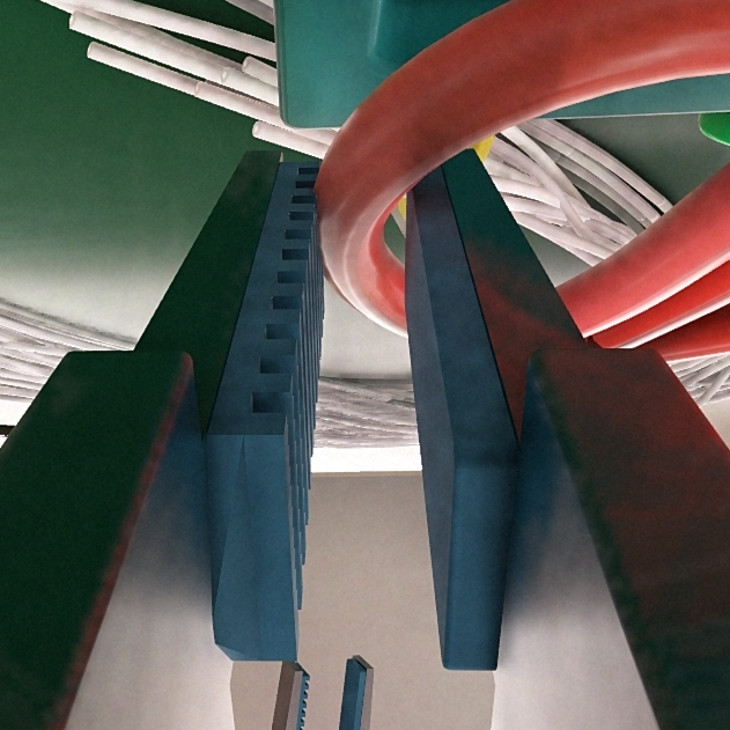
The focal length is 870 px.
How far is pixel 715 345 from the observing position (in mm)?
117

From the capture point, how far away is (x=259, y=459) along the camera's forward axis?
0.044m

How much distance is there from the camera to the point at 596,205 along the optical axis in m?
0.314

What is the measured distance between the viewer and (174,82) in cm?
20.4

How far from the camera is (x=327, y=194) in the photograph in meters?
0.071

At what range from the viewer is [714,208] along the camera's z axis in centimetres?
7.7

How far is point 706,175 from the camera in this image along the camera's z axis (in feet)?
0.965

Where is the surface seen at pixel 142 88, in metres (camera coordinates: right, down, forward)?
(-0.060, -0.075, 0.232)

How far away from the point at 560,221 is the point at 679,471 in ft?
0.831

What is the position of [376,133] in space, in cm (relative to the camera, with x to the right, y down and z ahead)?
(0.1, -1.7, 6.2)

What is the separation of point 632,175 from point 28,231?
0.215 m

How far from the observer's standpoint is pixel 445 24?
0.117m

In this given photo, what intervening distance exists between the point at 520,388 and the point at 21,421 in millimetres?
25

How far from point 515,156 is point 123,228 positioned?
153mm

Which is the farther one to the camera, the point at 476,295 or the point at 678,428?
the point at 476,295

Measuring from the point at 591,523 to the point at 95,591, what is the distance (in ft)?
0.053

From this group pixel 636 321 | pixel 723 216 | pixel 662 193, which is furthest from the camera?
pixel 662 193

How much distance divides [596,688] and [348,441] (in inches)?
19.69

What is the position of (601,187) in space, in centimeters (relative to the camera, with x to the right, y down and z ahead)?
(7.9, -5.9, 29.0)

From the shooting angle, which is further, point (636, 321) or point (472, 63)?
point (636, 321)

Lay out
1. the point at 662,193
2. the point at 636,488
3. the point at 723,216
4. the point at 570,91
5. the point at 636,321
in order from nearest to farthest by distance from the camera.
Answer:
the point at 636,488
the point at 570,91
the point at 723,216
the point at 636,321
the point at 662,193

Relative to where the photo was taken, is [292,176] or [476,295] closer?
[476,295]

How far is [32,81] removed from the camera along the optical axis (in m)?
0.227
